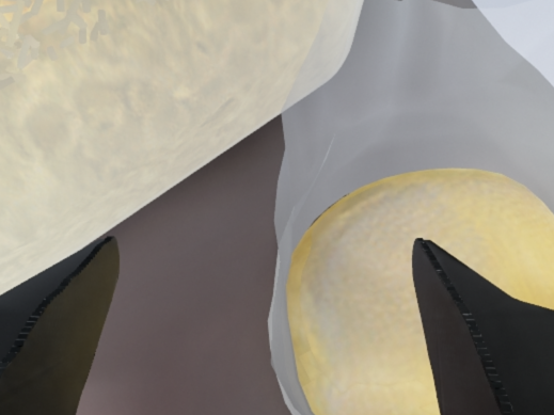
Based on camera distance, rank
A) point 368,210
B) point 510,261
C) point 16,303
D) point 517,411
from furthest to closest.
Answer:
1. point 368,210
2. point 510,261
3. point 16,303
4. point 517,411

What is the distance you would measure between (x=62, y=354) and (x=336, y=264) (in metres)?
0.14

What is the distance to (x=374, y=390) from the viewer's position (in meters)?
0.21

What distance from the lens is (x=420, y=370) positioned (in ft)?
0.68

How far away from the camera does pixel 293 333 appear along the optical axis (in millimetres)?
227

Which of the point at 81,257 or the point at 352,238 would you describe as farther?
the point at 352,238

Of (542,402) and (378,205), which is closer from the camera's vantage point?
(542,402)

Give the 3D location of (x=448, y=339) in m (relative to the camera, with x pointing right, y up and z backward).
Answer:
(0.022, -0.017, -0.087)

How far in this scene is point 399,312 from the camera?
21.1 centimetres

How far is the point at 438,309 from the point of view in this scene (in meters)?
0.09

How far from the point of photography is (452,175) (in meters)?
0.25

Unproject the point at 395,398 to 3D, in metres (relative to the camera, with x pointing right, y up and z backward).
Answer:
(0.038, -0.061, -0.214)

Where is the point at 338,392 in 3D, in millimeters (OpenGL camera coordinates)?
(20, -60, -219)

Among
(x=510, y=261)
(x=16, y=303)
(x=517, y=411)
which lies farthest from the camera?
(x=510, y=261)

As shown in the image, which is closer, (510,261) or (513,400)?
(513,400)

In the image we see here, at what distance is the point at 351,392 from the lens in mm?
217

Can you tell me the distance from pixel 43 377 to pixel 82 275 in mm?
19

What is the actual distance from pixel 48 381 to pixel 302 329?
145mm

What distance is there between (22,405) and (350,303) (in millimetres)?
151

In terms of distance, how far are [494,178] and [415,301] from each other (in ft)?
0.21

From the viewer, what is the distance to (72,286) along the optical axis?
0.09 meters

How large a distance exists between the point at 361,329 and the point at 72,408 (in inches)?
5.27

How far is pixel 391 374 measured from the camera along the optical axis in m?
0.21
